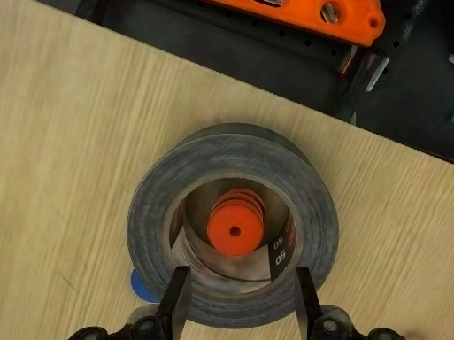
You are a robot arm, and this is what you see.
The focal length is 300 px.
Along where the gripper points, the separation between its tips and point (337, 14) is 13.7 cm.
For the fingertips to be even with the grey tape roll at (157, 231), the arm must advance 1.8 cm.
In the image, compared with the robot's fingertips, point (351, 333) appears lower.
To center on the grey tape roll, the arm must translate left.
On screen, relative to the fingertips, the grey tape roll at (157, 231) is higher.
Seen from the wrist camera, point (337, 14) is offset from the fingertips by 7.9 cm right.
